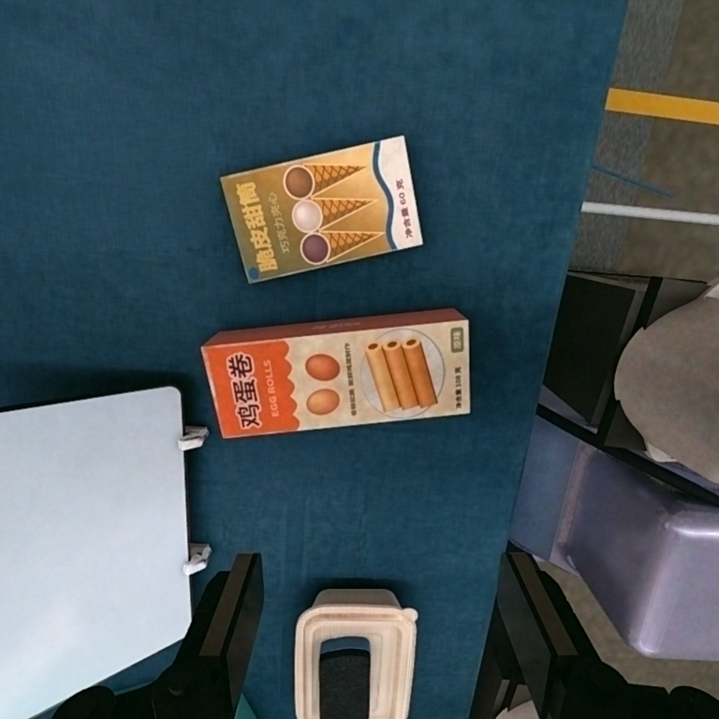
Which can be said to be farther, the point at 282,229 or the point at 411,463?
the point at 411,463

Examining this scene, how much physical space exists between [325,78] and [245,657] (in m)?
0.391

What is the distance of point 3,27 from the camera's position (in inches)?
13.48

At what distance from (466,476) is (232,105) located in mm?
413

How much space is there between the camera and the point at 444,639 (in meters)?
0.533

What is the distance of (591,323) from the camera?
48.0 centimetres

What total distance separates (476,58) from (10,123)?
0.386 meters

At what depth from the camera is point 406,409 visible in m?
0.384

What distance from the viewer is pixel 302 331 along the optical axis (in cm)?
38.0

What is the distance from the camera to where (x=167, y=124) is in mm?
365

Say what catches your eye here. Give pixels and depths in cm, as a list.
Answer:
- white stand (195, 561): 45.4 cm
- dark eraser (335, 695): 46.0 cm

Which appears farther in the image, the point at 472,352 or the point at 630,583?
the point at 630,583

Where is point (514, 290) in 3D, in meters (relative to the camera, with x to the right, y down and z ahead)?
(0.145, -0.065, 0.411)

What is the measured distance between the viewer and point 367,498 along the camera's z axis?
47.3 centimetres

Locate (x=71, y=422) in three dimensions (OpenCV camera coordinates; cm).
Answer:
(-23.0, 5.0, 34.9)

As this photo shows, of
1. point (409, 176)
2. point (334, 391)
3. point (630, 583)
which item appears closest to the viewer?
point (409, 176)

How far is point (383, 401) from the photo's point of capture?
0.382 metres

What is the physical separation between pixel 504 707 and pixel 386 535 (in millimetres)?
304
